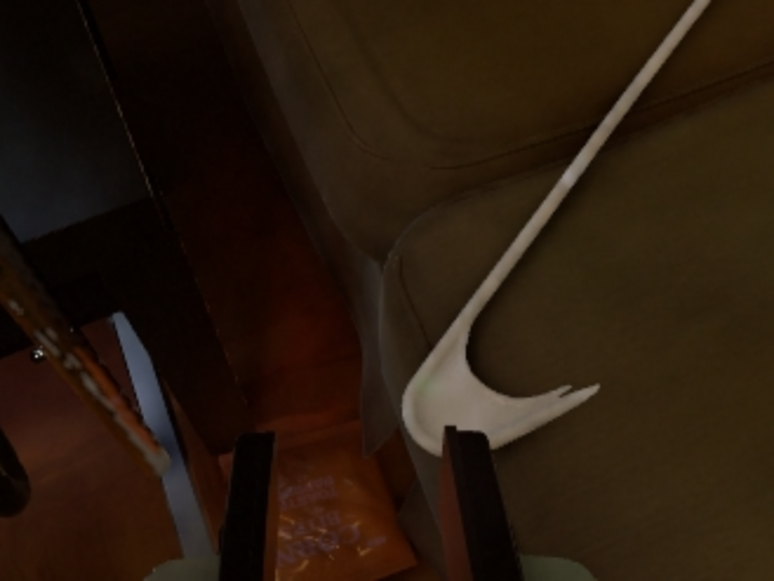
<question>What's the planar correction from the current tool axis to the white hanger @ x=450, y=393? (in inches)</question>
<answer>right by 1.8, down by 4.9</answer>
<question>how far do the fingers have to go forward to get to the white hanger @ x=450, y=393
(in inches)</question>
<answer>7.1</answer>
